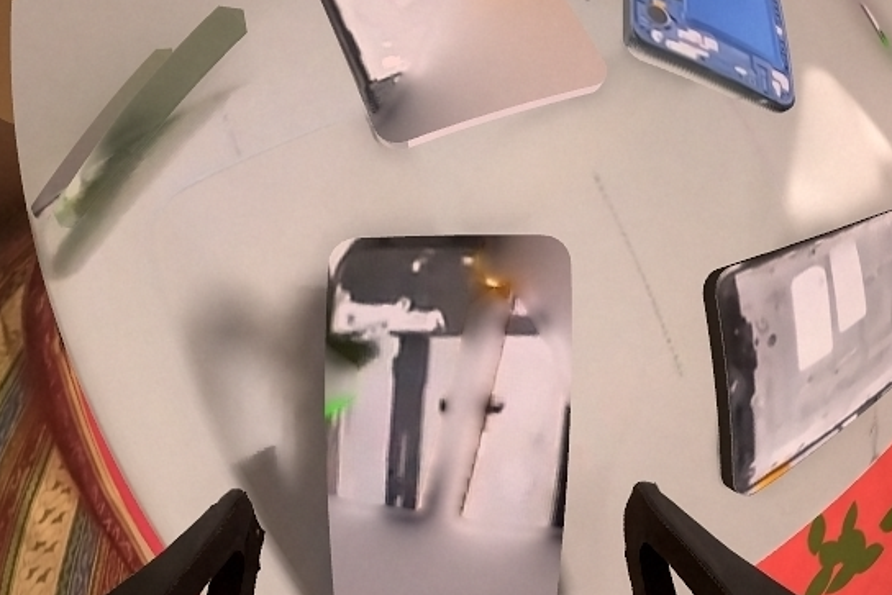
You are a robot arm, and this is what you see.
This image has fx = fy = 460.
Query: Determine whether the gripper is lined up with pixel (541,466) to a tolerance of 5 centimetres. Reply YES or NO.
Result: YES
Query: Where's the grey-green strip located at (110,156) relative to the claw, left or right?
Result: left
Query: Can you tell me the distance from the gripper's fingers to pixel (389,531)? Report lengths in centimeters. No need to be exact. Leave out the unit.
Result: 4
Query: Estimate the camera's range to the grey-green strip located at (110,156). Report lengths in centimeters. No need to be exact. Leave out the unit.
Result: 12
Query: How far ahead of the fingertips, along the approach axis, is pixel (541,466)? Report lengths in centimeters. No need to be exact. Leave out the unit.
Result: 3
